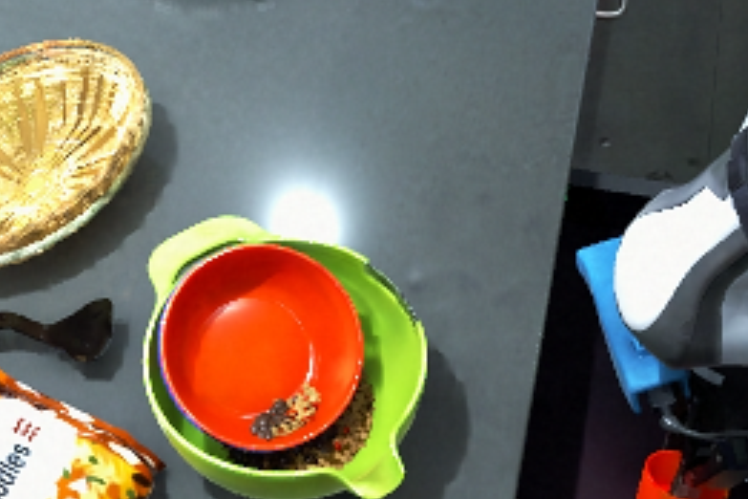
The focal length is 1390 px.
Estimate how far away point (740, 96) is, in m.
2.37
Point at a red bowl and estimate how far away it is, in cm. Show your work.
Location: (308, 325)
Opposite edges: (262, 244), (262, 450)
Apparent span = 450 - 244 = 206 px
Real span ≈ 13.9 cm
Depth = focal length * real span / apparent span = 1390 * 13.9 / 206 = 93.8 cm
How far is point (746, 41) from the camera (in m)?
2.46
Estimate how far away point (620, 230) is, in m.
1.22
